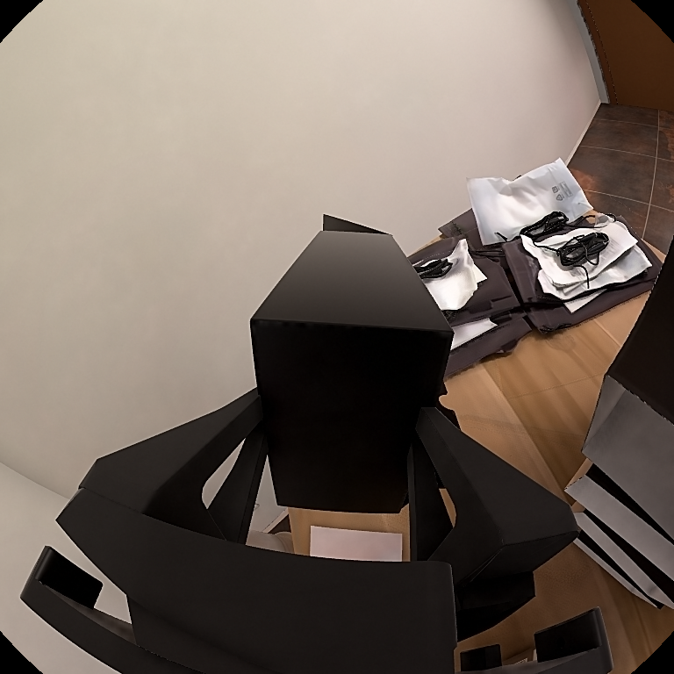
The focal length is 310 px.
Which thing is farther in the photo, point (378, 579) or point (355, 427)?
point (355, 427)

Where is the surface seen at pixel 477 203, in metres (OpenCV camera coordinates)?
(0.203, -0.193, 0.384)

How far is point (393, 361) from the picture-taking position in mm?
89

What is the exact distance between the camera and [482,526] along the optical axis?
0.04 meters

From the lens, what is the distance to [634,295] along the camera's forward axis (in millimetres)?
234

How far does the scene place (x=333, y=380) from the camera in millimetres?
93

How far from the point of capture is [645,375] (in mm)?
41

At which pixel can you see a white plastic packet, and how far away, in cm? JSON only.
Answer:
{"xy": [503, 204], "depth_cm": 38.2}

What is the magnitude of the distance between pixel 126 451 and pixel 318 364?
2.27 inches

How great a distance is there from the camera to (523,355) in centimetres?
29.8

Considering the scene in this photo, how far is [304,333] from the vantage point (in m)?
0.09

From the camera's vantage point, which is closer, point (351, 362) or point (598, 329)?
point (351, 362)

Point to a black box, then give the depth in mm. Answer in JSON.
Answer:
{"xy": [344, 308], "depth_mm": 95}

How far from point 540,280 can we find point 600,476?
28.5 cm

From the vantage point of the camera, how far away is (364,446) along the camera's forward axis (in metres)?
0.11

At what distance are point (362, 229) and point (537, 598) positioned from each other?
37.9 cm

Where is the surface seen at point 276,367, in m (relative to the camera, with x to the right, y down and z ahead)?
(-0.018, 0.009, 0.092)

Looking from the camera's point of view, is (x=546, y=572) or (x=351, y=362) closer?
(x=351, y=362)

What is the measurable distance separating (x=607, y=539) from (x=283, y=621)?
229mm
